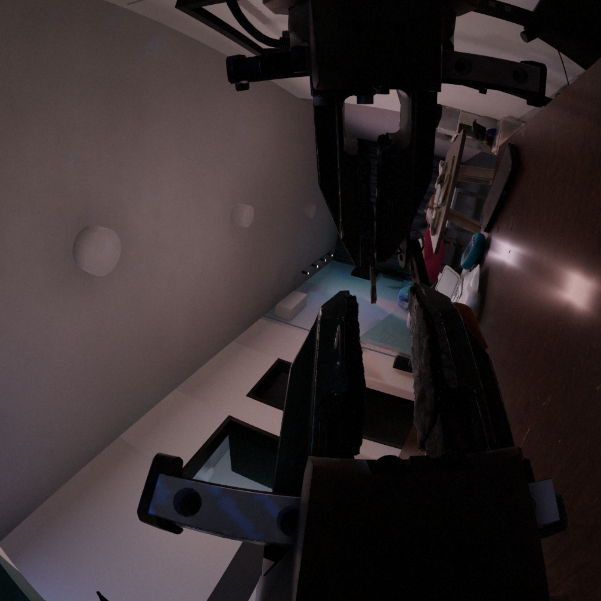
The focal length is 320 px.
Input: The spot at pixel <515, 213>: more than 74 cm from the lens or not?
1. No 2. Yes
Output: 1. No
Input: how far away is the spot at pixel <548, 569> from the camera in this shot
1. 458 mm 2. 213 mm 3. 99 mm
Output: 3. 99 mm
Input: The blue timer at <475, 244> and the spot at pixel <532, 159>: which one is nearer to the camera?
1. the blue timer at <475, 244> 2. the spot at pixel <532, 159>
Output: 2. the spot at pixel <532, 159>
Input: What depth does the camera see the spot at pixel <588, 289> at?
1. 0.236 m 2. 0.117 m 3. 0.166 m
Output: 3. 0.166 m
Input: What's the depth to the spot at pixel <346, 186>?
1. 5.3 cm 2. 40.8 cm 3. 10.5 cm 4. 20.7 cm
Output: 3. 10.5 cm
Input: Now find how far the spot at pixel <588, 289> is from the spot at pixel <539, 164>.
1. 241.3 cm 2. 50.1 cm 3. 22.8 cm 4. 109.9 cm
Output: 3. 22.8 cm
